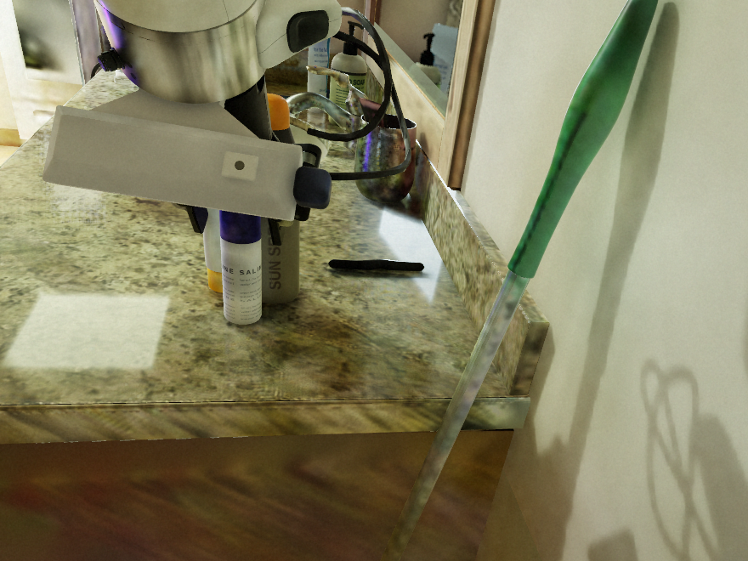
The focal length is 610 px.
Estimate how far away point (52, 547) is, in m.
0.553
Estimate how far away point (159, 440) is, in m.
0.507
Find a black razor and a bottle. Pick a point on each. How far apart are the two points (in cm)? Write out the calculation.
Black razor: at (347, 265), depth ≈ 69.7 cm
Bottle: at (235, 295), depth ≈ 55.7 cm
Difference across the image ≈ 9.7 cm
Depth difference = 69.7 - 55.7 = 14.0 cm
Straight-line distance = sqrt(difference across the image^2 + depth difference^2) = sqrt(9.7^2 + 14.0^2) = 17.0 cm
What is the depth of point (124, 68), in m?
0.338
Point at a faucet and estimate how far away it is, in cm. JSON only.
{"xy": [350, 125], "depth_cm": 106.3}
